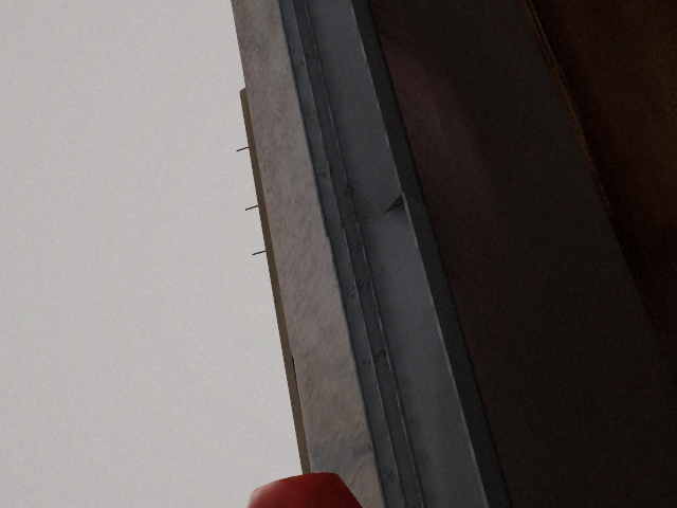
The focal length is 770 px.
Query: Please estimate how far the spot at pixel (529,113) lies from the spot at pixel (584,363). (in mm)
Result: 399
Query: The spot at pixel (669,294) closer than 700 millimeters to the lens? Reply YES or NO.
Result: NO
Query: the spot at pixel (305,368) further than 300 millimeters from cam
Reply YES or NO.
Result: YES
Query: Depth of the spot at pixel (337,342) from the viewer? (in mm)
Result: 601
Query: How far away from the viewer does the spot at pixel (529,113) sit? (in mm)
Result: 1009
